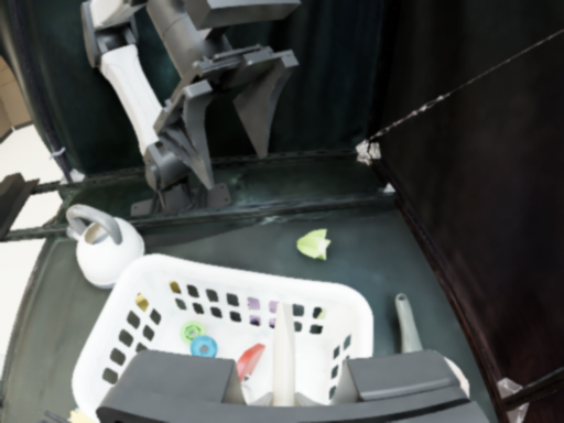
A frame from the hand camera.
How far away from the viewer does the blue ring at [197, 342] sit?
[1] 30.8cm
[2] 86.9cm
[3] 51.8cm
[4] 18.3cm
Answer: 1
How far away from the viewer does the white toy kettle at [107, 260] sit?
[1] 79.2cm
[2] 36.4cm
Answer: 2
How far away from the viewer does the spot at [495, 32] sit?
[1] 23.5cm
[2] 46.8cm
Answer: 1
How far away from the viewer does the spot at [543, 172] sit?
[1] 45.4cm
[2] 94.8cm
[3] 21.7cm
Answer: 3
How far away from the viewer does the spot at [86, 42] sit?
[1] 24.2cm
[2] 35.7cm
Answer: 2
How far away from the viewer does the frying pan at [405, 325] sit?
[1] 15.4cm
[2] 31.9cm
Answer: 2
